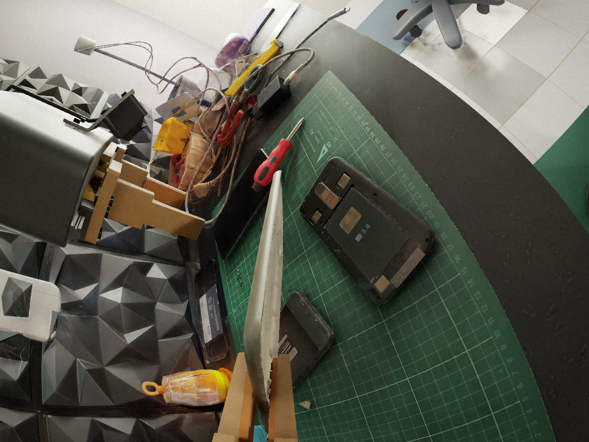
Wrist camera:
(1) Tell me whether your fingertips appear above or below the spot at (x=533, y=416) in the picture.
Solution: The fingertips appear above the spot at (x=533, y=416) in the picture.
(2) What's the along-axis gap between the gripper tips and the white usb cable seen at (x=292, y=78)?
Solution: Roughly 13.9in ahead of the tips.
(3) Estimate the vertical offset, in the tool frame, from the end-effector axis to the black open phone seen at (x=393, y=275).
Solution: In the tool frame, the vertical correction needed to align with the black open phone seen at (x=393, y=275) is 1.3in down.
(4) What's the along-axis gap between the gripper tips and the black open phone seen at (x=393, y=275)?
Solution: Roughly 3.7in ahead of the tips.
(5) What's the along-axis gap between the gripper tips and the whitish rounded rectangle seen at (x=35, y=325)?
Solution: Roughly 3.2in ahead of the tips.
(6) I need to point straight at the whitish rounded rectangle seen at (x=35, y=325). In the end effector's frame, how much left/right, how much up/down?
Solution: To center the whitish rounded rectangle seen at (x=35, y=325) on the tool axis, the gripper moves 12.4in to the left and 5.1in down.
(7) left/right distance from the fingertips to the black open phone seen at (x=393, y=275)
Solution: Roughly 3.4in to the right for the black open phone seen at (x=393, y=275).
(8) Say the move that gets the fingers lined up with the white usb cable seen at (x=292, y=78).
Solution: 0.4in to the right and 3.9in up, then it's aligned.
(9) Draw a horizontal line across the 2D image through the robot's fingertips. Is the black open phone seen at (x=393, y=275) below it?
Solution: No.
